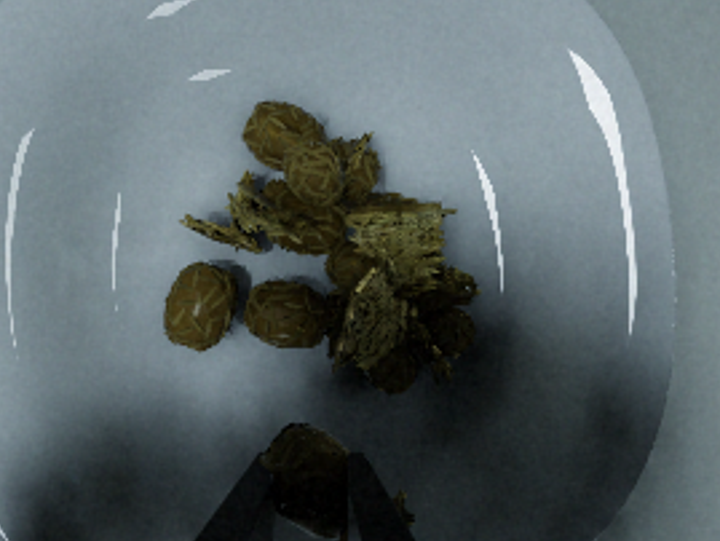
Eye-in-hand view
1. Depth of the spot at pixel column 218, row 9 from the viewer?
approx. 169 mm
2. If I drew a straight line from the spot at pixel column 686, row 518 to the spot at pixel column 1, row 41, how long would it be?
approx. 282 mm
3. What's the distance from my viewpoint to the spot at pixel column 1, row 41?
approx. 145 mm
